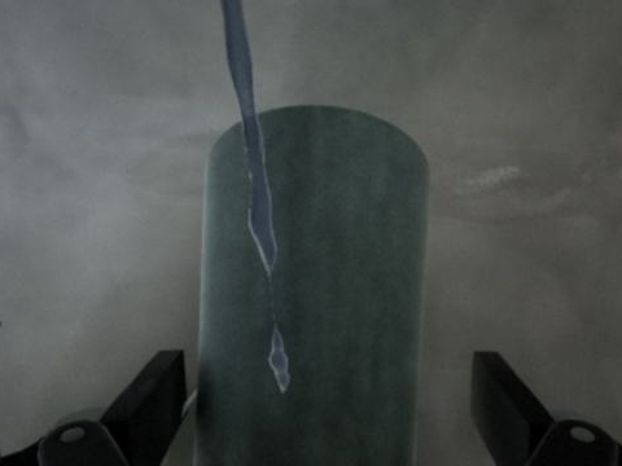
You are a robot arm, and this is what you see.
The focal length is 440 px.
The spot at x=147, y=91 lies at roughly 238 millimeters from the camera.
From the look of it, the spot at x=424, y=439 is 158 millimeters from the camera.
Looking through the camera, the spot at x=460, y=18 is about 192 millimeters away.
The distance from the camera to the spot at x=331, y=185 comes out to 128 millimeters.
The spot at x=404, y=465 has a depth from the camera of 112 millimeters.
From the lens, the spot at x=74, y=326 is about 191 millimeters away.
